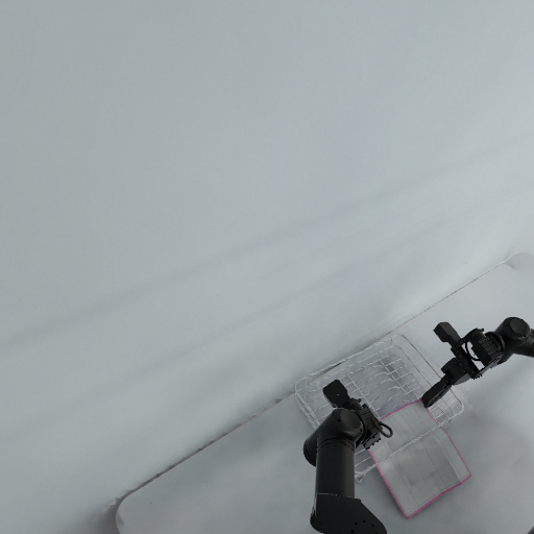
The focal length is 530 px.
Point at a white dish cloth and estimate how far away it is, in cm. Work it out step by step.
Location: (445, 470)
Opposite edges: (391, 493), (458, 451)
Apparent span = sqrt((458 - 391)**2 + (493 - 451)**2) = 79 px
Physical span ~ 21.9 cm
Distance = focal length * physical span / apparent span = 530 * 21.9 / 79 = 146.9 cm
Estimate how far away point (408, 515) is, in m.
1.36
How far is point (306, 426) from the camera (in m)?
1.48
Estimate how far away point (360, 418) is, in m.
1.12
